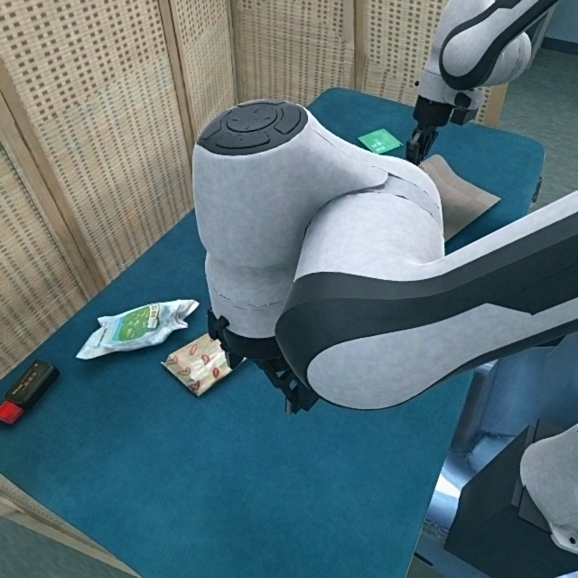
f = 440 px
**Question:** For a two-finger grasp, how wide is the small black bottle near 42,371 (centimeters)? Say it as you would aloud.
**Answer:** Five centimetres.

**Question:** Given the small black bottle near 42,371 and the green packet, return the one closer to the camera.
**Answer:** The small black bottle.

